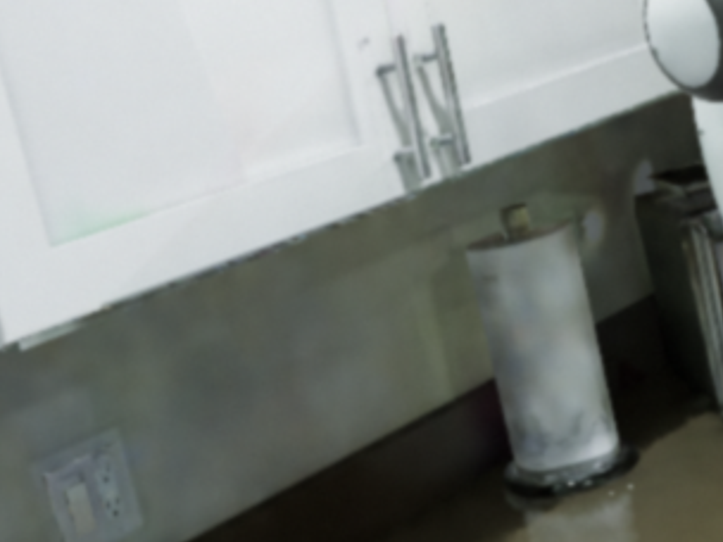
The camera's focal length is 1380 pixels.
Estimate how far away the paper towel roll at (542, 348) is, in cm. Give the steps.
Physical span ≈ 29.7 cm
Edges: (518, 237), (571, 474)
Span in pixels = √((571 - 518)² + (474 - 237)²) = 243 px
Distance = focal length × physical span / span in pixels = 1380 × 29.7 / 243 = 168.7 cm
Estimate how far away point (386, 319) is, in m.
1.710
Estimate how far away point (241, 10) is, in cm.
114.0
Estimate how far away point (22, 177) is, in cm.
101.5
